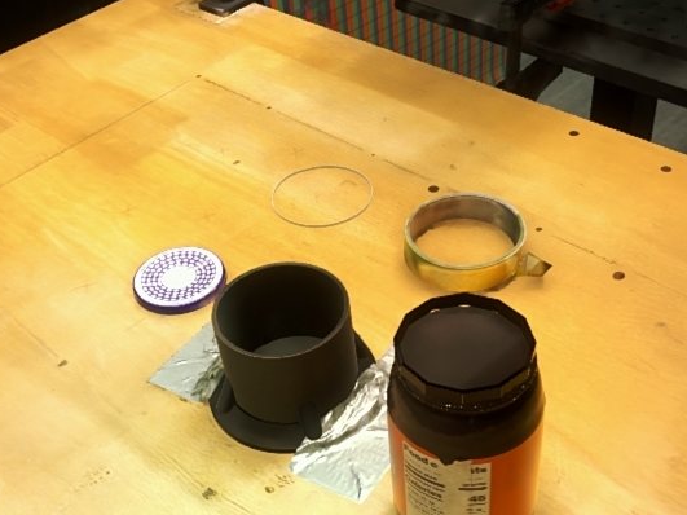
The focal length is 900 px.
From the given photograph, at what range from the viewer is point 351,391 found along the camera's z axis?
54.7cm

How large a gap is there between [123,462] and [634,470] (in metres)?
0.28

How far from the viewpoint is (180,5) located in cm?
100.2

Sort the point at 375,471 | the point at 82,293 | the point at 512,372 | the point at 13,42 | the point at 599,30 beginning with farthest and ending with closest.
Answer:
1. the point at 13,42
2. the point at 599,30
3. the point at 82,293
4. the point at 375,471
5. the point at 512,372

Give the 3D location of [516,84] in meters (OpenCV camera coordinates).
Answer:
(0.174, -0.174, 0.922)

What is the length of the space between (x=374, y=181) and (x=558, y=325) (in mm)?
203

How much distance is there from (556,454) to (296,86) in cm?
46.1

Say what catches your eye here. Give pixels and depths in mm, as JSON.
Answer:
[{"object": "dark container", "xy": [461, 404], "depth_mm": 375}, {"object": "tape roll", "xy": [462, 273], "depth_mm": 594}, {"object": "black holder", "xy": [260, 343], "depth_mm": 575}]

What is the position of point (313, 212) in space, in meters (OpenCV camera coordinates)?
(-0.023, -0.034, 0.688)

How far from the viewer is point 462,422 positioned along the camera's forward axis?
379 millimetres

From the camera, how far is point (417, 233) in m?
0.66

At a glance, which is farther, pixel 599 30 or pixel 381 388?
pixel 599 30

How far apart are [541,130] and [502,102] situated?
0.175 ft

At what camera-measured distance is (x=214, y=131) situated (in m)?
0.79

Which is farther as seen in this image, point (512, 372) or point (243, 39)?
point (243, 39)

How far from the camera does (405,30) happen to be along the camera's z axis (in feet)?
5.97

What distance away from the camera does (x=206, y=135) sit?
31.00 inches

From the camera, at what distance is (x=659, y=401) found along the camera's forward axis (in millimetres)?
524
